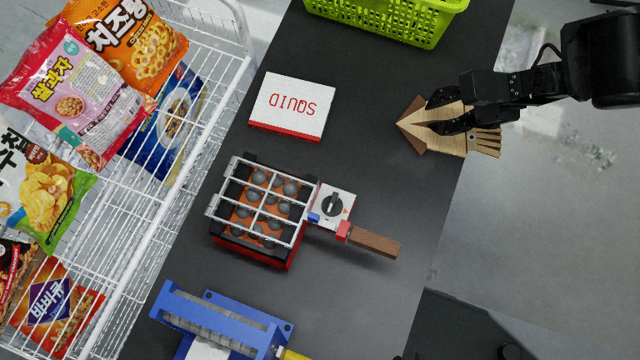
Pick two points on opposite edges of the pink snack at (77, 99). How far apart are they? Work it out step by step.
Actual size ≈ 22.5 cm
Endpoints: (24, 52), (124, 141)
Apparent size = √((124 − 24)² + (141 − 52)²) = 134 px
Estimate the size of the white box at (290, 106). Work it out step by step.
Actual size ≈ 14.0 cm
Endpoints: (256, 98), (327, 116)
Apparent size = √((327 − 256)² + (116 − 98)²) = 73 px
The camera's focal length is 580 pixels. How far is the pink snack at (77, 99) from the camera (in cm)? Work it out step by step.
Depth = focal length × actual size / apparent size = 580 × 22.5 / 134 = 97.4 cm
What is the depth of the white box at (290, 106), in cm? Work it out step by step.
Depth = focal length × actual size / apparent size = 580 × 14.0 / 73 = 111.2 cm
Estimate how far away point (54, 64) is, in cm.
95.9
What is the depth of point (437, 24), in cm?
105.1
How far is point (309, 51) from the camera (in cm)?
116.2
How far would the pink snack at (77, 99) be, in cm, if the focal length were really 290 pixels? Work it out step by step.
Depth = focal length × actual size / apparent size = 290 × 22.5 / 134 = 48.7 cm
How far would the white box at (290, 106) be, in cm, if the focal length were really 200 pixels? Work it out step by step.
Depth = focal length × actual size / apparent size = 200 × 14.0 / 73 = 38.4 cm
